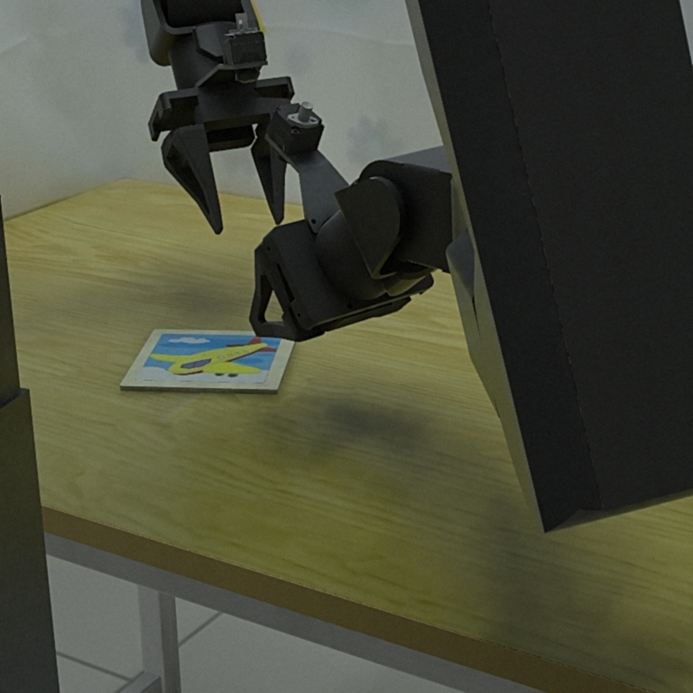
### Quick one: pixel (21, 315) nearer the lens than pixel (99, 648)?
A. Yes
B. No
A. Yes

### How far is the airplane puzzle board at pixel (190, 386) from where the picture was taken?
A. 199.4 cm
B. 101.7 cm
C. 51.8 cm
B. 101.7 cm

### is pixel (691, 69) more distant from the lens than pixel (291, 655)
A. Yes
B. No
B. No

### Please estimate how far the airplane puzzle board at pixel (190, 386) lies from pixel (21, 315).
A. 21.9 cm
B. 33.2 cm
A. 21.9 cm

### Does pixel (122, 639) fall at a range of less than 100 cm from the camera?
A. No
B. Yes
A. No

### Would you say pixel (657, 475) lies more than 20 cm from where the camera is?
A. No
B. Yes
B. Yes

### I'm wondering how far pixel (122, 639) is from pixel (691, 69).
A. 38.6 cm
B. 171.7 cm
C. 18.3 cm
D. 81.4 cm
B. 171.7 cm

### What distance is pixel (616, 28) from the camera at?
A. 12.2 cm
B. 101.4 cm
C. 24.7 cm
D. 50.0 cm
D. 50.0 cm

